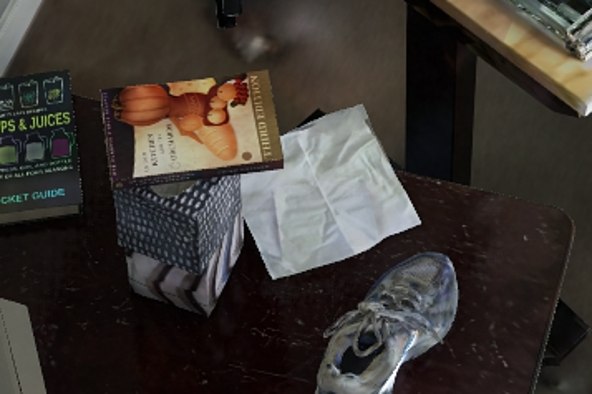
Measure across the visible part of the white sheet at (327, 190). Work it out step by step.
Actual size ≈ 21.0 cm
Endpoints: (249, 228), (389, 160)
Apparent size = √((389 - 249)² + (228 - 160)²) = 156 px
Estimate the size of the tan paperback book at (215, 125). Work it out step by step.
Actual size ≈ 20.2 cm
Endpoints: (106, 140), (276, 118)
Apparent size = √((276 - 106)² + (140 - 118)²) = 171 px
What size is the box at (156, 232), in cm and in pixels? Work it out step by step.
Actual size ≈ 13.7 cm
Endpoints: (117, 237), (230, 223)
Apparent size = √((230 - 117)² + (237 - 223)²) = 114 px
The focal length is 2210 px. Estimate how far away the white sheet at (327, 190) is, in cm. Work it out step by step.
Distance = focal length × actual size / apparent size = 2210 × 21.0 / 156 = 297.5 cm
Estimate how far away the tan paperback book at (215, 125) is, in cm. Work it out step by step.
Distance = focal length × actual size / apparent size = 2210 × 20.2 / 171 = 261.1 cm
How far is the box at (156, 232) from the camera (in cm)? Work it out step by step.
Distance = focal length × actual size / apparent size = 2210 × 13.7 / 114 = 265.6 cm
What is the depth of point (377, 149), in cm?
293.8
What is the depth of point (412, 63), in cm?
331.7
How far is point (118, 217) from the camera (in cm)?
265.4
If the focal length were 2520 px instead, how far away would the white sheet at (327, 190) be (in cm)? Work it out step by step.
Distance = focal length × actual size / apparent size = 2520 × 21.0 / 156 = 339.2 cm
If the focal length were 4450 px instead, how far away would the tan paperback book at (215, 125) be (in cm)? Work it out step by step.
Distance = focal length × actual size / apparent size = 4450 × 20.2 / 171 = 525.7 cm
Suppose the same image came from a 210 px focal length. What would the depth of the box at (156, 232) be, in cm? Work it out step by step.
Distance = focal length × actual size / apparent size = 210 × 13.7 / 114 = 25.2 cm
